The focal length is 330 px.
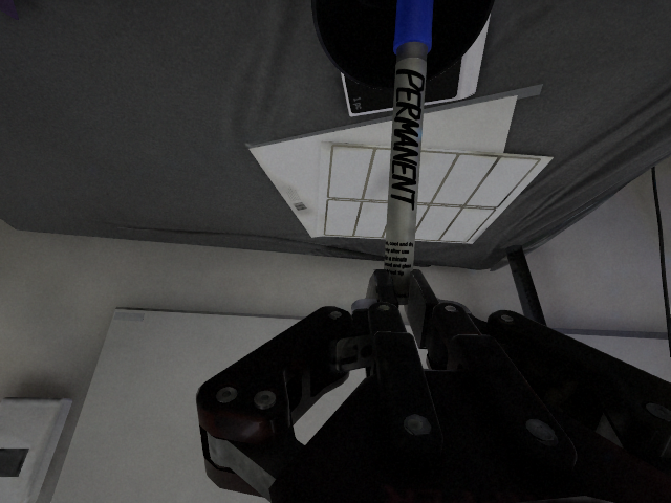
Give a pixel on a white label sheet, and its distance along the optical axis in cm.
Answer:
(467, 195), 46.2 cm

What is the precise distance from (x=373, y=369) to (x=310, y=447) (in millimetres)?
35

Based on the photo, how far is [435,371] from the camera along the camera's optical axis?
94 millimetres

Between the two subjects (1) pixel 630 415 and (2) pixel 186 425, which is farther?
(2) pixel 186 425

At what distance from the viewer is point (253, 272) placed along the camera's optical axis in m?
0.611

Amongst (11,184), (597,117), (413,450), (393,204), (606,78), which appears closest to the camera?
(413,450)

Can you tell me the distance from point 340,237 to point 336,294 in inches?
4.43

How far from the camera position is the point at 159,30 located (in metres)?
0.278

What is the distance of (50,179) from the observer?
45.4 centimetres

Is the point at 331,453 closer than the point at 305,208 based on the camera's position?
Yes

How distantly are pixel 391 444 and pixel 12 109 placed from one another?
494 mm

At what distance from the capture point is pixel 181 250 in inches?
23.96

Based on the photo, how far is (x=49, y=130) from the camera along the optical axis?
0.376 m

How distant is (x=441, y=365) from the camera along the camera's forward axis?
127 millimetres

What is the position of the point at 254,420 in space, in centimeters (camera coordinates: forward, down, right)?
(7.5, 3.9, -1.9)

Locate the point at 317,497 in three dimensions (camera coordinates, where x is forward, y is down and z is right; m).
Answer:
(0.061, 0.045, -0.003)

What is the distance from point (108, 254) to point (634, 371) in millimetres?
694

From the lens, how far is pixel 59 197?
1.608ft
